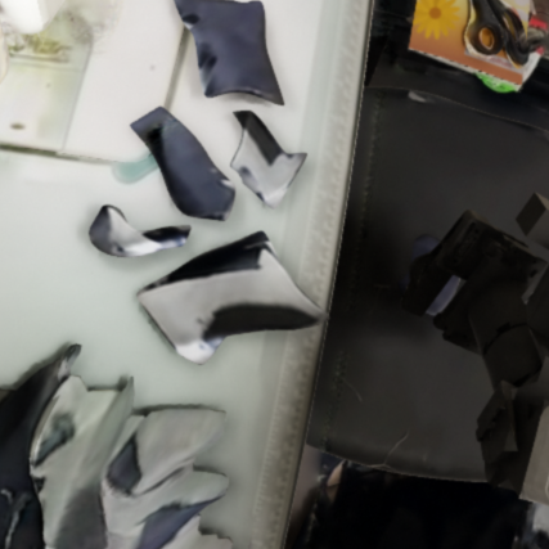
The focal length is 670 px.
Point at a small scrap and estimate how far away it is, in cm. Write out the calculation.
Position in the image: (104, 235)
Endpoints: (91, 225), (176, 247)
Size in pixels = sqrt((176 - 91)^2 + (247 - 225)^2) = 88 px
Physical size: about 4.7 cm
Distance from the camera = focal length * physical size / size in pixels = 670 * 4.7 / 88 = 35.8 cm
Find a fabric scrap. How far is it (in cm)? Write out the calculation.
Position in the image: (216, 309)
Endpoints: (158, 328), (290, 277)
Size in pixels = sqrt((290 - 158)^2 + (328 - 277)^2) = 142 px
Physical size: about 7.6 cm
Distance from the camera = focal length * physical size / size in pixels = 670 * 7.6 / 142 = 35.9 cm
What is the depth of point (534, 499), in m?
0.325
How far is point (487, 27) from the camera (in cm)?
62.9
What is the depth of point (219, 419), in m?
0.341
